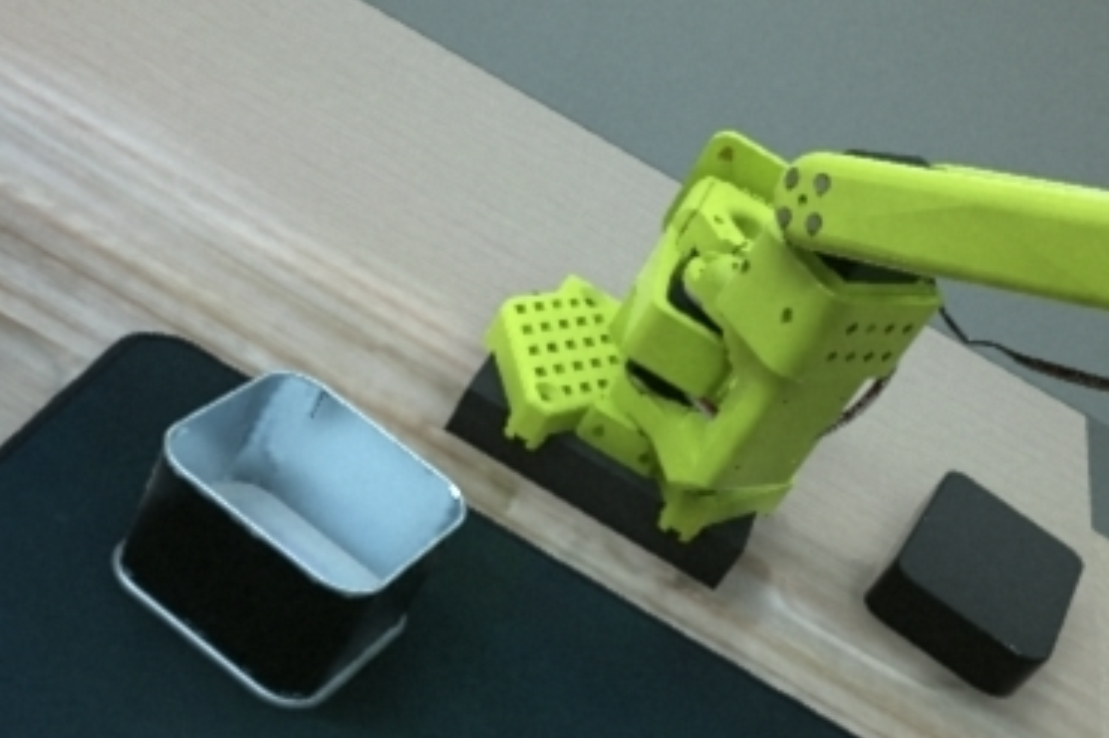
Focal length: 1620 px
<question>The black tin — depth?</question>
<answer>372 mm</answer>
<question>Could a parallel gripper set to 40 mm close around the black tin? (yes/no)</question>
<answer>no</answer>
